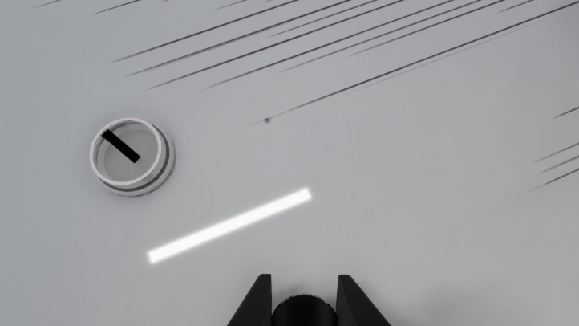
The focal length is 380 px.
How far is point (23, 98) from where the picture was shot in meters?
0.151

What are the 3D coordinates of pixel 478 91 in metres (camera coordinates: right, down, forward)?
(0.077, -0.029, 0.153)

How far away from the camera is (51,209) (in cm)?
13.9

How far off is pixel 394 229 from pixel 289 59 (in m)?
0.080

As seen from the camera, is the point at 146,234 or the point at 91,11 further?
the point at 91,11

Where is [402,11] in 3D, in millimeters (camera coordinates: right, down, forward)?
(49, -66, 164)

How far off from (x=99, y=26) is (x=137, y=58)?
0.023 meters

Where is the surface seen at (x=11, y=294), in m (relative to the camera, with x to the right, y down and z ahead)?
(-0.095, 0.045, 0.130)

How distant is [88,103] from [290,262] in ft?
0.331

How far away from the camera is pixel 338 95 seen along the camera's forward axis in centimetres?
15.2

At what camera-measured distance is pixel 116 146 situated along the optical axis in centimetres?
14.3

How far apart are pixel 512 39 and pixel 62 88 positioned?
18.8cm

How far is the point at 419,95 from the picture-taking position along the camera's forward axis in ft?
0.500

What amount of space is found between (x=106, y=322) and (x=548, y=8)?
216 mm

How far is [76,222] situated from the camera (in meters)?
0.137

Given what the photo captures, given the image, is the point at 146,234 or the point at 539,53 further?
the point at 539,53

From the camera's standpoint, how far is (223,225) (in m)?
0.137

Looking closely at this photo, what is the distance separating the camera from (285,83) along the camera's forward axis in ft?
0.504

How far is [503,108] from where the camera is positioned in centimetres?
15.1
